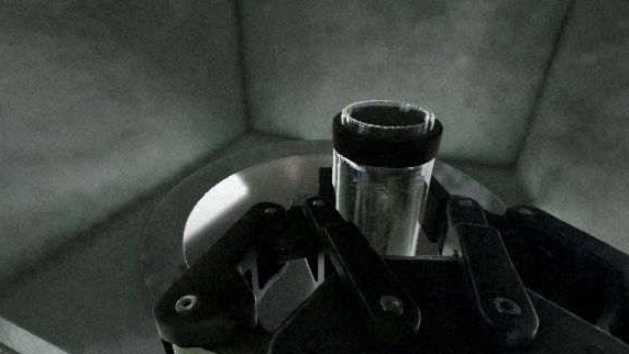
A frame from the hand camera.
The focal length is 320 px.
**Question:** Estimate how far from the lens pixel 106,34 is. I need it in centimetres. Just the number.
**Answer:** 24.2

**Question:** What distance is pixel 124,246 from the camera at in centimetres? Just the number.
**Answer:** 24.0

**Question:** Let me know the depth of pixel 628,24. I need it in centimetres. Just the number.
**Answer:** 19.1

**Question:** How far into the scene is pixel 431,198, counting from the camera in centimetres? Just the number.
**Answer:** 13.9

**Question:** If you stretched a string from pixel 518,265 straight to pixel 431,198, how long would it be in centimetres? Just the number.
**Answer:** 3.9

